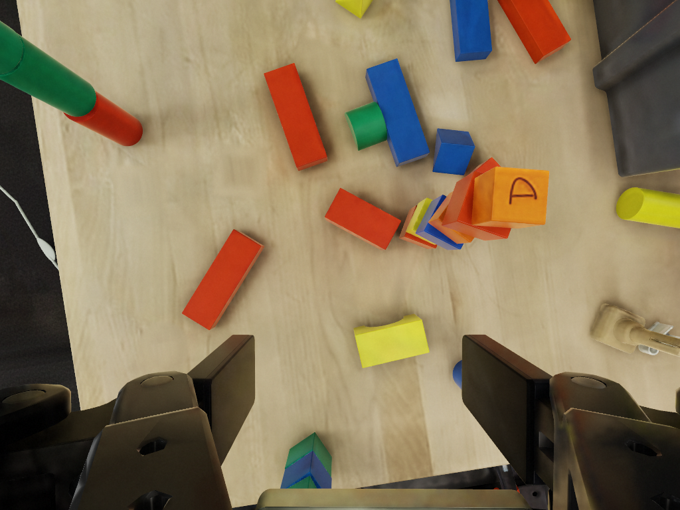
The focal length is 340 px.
> Along the gripper frame's vertical axis, how far is the blue plank block seen at x=406, y=146 from where the gripper points? (in cm) Roughly is fine.
About 13 centimeters up.
> Distance from the jaw tips to the blue plank block seen at x=406, y=146 along the approach axis? (in cm) Roughly is fine.
Approx. 20 centimeters.
> where's the small blue block seen at x=457, y=155 from the tool tip, lateral vertical and depth
(in cm) Roughly is fine.
It needs 10 centimeters to the right, 12 centimeters up and 20 centimeters forward.
> gripper to the red block seen at x=524, y=13: go left or go right?
Looks like right.
> Shift the hand to face the red plank block seen at x=291, y=94: how much over and up or down? (in cm) Roughly is fine.
That's 5 centimeters to the left and 18 centimeters up.
> quick check: the blue plank block seen at x=406, y=146 left or right of the tool tip
I'm going with right.
